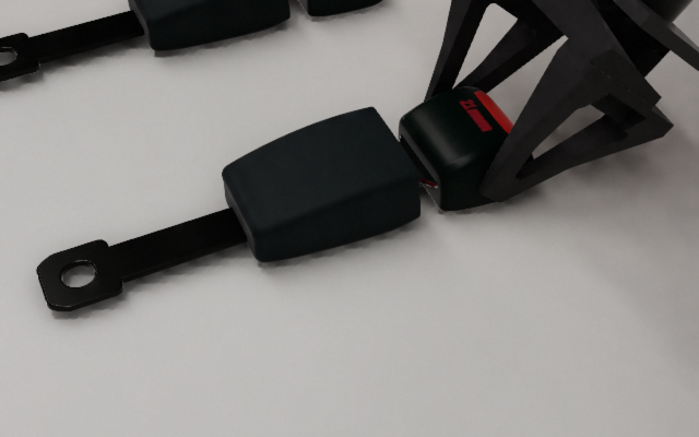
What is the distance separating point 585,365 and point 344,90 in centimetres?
18.9

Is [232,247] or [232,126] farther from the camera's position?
[232,126]

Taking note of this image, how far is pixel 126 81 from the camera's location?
0.56 meters

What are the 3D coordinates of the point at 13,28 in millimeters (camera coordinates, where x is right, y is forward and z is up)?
(-171, 586, 97)

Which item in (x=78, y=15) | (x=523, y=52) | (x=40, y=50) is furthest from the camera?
(x=78, y=15)

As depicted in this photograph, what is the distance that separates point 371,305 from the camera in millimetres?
461

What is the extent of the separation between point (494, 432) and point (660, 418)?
6.2cm

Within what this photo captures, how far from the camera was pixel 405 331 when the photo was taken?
1.483 ft

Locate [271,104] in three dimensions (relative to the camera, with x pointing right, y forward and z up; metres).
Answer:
(-0.037, 0.547, 0.054)

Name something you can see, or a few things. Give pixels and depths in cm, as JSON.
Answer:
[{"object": "black seat belt buckle", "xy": [316, 193], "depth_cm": 46.2}]

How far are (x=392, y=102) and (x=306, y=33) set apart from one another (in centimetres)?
6.9

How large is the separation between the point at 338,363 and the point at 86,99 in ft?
0.65

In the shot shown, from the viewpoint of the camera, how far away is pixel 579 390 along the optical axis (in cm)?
43.3

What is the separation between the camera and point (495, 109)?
0.50 metres

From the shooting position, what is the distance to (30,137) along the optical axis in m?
0.53

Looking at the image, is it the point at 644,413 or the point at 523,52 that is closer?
the point at 644,413

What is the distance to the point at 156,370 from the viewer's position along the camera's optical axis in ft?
1.43

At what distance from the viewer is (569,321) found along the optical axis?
17.97 inches
